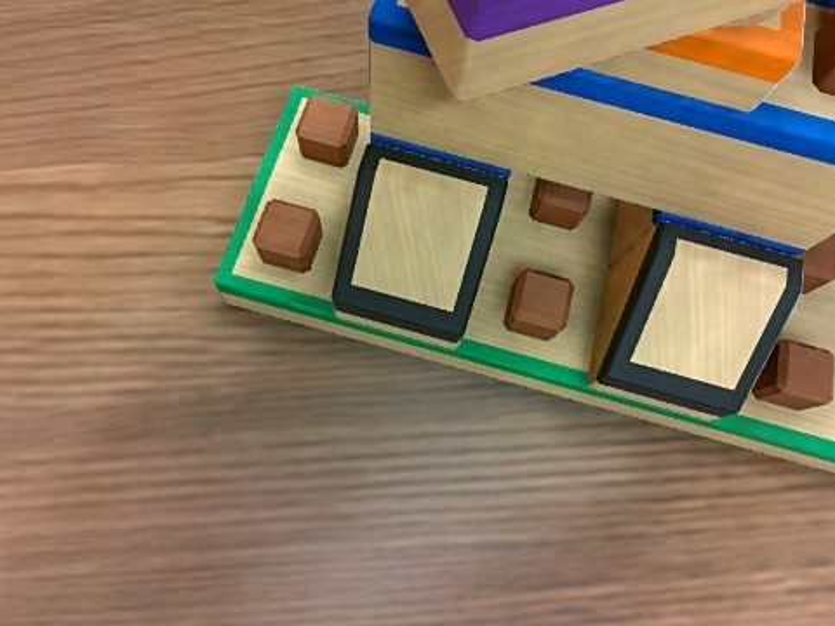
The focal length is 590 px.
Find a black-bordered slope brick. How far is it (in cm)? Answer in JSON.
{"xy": [701, 331], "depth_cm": 12.5}
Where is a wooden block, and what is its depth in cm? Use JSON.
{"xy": [634, 216], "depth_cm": 14.2}
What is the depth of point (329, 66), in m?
0.188
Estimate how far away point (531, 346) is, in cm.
14.6
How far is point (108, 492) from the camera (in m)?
0.147
